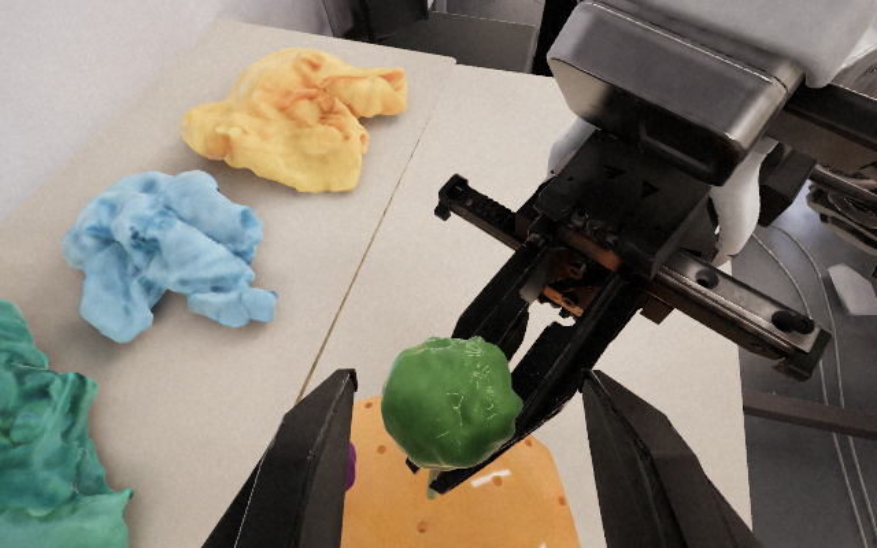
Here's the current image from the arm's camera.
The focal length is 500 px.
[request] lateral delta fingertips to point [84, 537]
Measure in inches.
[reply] left by 10.4
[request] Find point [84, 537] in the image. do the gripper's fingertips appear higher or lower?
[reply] higher
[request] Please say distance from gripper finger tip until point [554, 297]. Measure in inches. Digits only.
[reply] 3.2
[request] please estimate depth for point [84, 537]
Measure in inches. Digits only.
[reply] 14.4
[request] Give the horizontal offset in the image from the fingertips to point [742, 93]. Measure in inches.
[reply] right by 1.7
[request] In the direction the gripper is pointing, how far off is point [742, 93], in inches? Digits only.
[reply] 0.5
